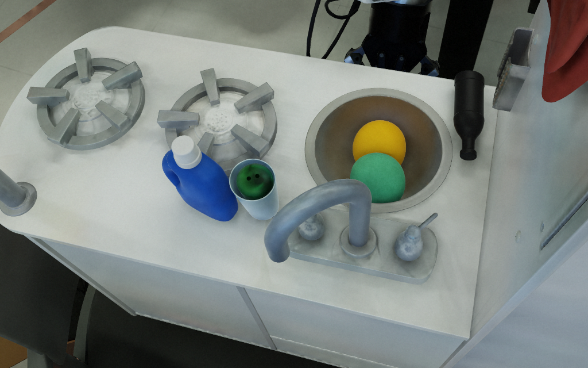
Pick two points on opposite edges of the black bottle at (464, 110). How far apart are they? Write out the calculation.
Actual size: about 3.2 cm
Edge pixels: (454, 110), (484, 110)
Size in the image = 484 - 454 = 30 px
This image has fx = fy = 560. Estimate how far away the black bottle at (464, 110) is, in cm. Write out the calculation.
Depth = focal length * actual size / size in the image = 560 * 3.2 / 30 = 59.7 cm
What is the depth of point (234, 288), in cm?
62.0
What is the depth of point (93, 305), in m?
1.010
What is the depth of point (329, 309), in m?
0.594
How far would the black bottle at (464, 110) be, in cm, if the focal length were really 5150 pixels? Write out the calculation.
Depth = focal length * actual size / size in the image = 5150 * 3.2 / 30 = 549.3 cm
